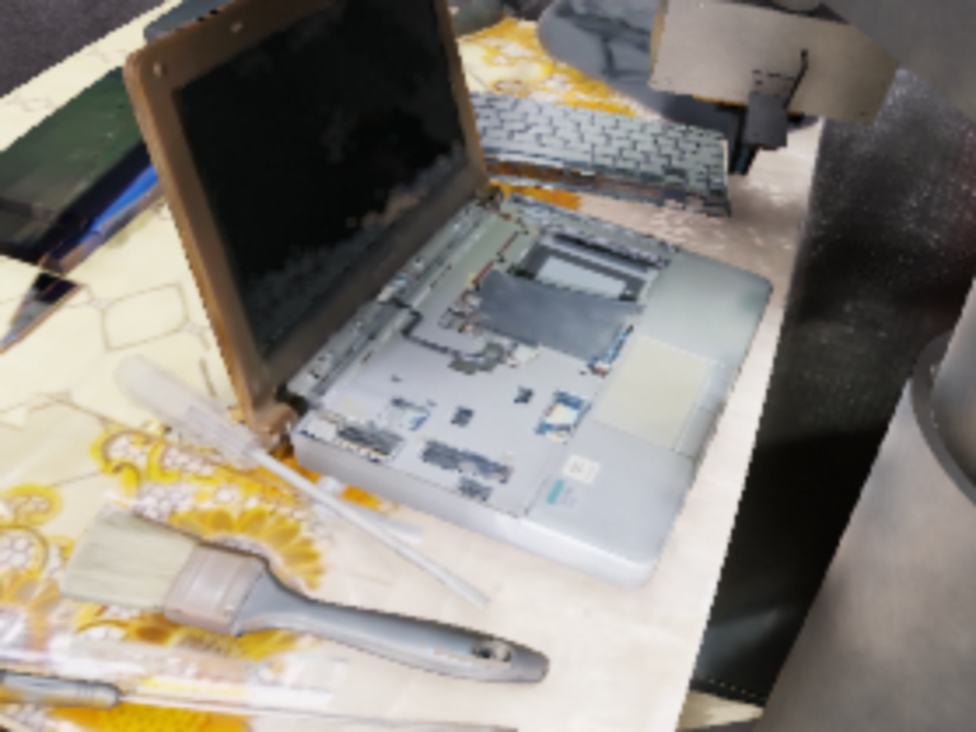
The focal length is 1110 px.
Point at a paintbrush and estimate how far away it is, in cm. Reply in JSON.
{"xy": [180, 576], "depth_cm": 44.6}
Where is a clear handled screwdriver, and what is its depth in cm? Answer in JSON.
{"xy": [145, 376], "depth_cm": 52.5}
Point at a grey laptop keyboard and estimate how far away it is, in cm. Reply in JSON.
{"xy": [578, 148], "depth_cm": 72.3}
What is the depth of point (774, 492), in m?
1.272
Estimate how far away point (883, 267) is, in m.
1.018
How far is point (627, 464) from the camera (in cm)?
48.7
